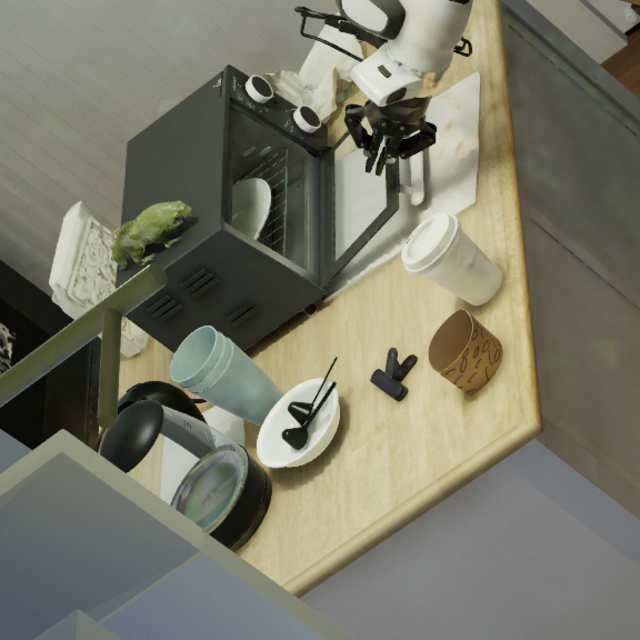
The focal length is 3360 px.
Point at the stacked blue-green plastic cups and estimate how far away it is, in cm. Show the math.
Location: (241, 385)
Edges: (224, 409), (256, 365)
Size in pixels = √((256 - 224)² + (409 - 365)²) = 54 px
Actual size ≈ 7.4 cm
Distance = focal length · actual size / size in pixels = 3360 · 7.4 / 54 = 460.4 cm
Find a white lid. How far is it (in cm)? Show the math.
Location: (439, 232)
Edges: (405, 268), (456, 217)
Size in pixels = √((456 - 405)² + (268 - 217)²) = 72 px
Actual size ≈ 9.3 cm
Distance = focal length · actual size / size in pixels = 3360 · 9.3 / 72 = 434.0 cm
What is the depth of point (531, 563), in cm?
433.4
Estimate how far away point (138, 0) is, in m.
6.17
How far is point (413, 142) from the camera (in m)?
4.51
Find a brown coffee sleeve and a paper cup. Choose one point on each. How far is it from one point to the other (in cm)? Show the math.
Brown coffee sleeve: pixel (473, 350), depth ≈ 424.0 cm
Paper cup: pixel (472, 267), depth ≈ 433.3 cm
Difference in the image plane ≈ 10.7 cm
Depth difference = 433.3 - 424.0 = 9.3 cm
Total distance = √(difference in the image plane² + depth difference²) = √(10.7² + 9.3²) = 14.2 cm
